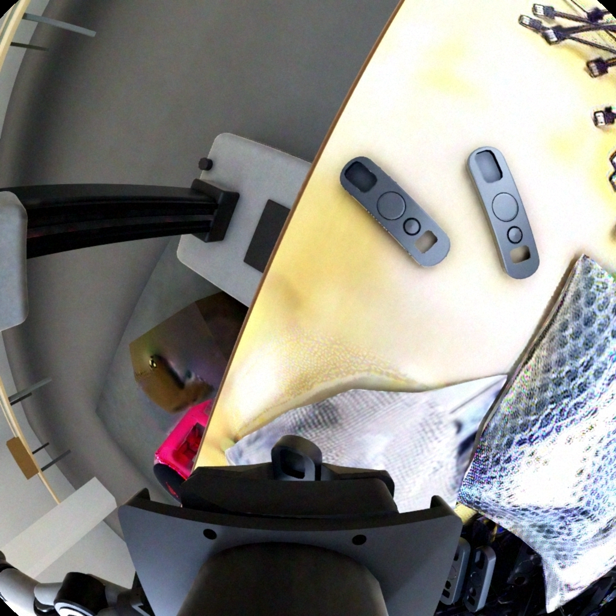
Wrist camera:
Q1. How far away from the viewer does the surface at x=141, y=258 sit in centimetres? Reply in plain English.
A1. The photo places the surface at x=141, y=258 at a depth of 128.7 cm.

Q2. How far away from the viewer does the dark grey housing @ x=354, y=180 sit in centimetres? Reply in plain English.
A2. The photo places the dark grey housing @ x=354, y=180 at a depth of 18.5 cm.

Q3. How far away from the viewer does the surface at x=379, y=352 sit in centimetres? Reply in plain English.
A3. The photo places the surface at x=379, y=352 at a depth of 21.7 cm.

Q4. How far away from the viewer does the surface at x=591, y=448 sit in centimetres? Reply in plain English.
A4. The photo places the surface at x=591, y=448 at a depth of 10.8 cm.

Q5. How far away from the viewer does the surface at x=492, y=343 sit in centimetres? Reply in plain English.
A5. The photo places the surface at x=492, y=343 at a depth of 18.4 cm.

